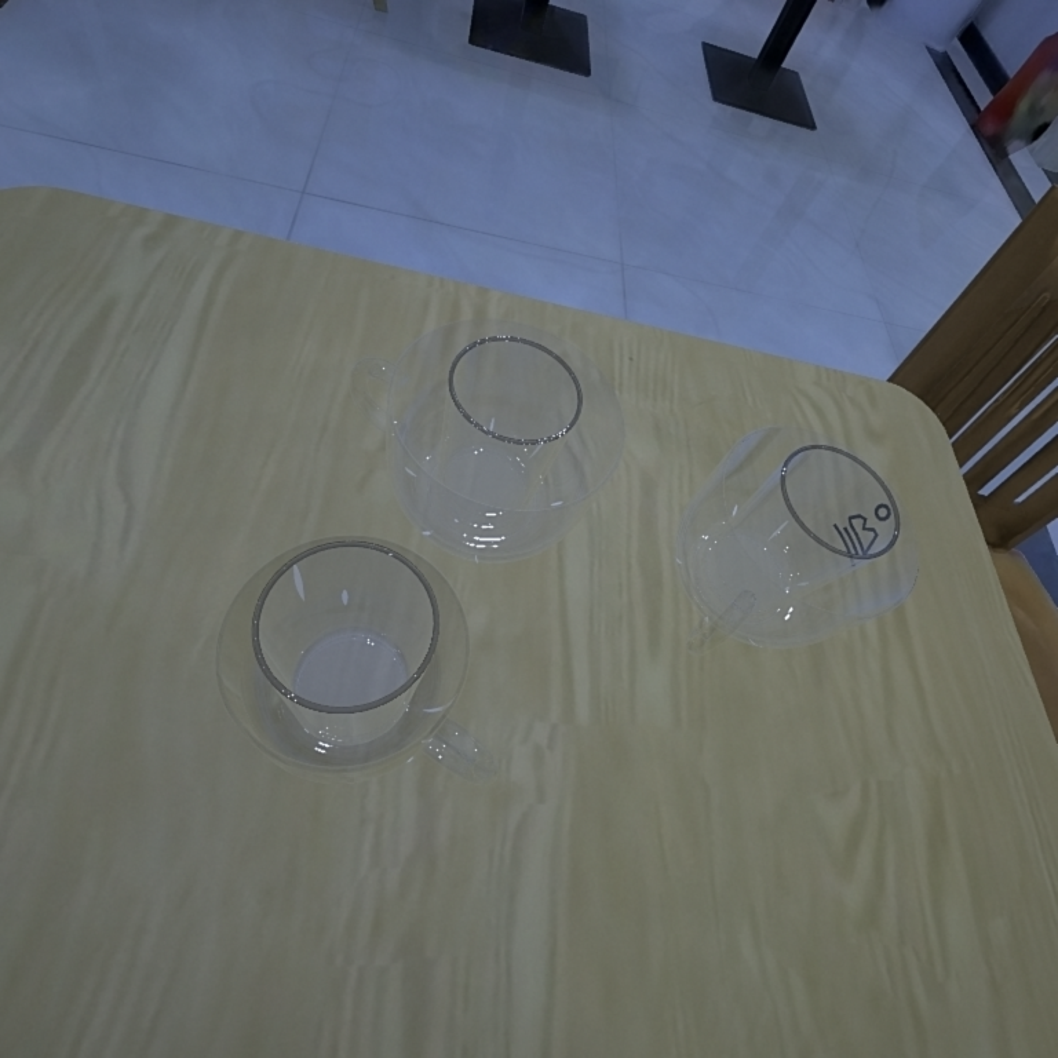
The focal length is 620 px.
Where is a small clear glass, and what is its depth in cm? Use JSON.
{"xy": [331, 642], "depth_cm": 24.7}
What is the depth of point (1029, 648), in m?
0.798
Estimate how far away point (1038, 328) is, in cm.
61.1
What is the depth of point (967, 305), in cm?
56.2
